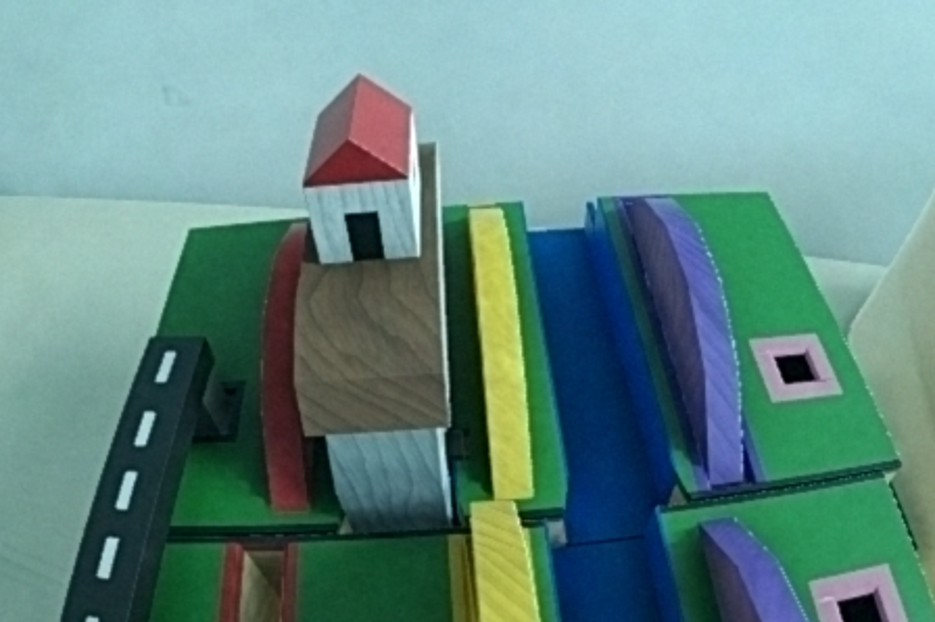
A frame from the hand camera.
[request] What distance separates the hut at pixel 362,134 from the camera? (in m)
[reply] Roughly 0.149m.
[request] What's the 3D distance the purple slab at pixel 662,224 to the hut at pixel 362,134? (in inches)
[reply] Close to 4.0in.
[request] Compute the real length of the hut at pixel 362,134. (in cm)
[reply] I make the hut at pixel 362,134 about 4.4cm.
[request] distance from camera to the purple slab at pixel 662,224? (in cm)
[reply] Looks like 21.3cm.
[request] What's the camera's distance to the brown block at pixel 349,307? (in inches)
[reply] 6.3in or so.
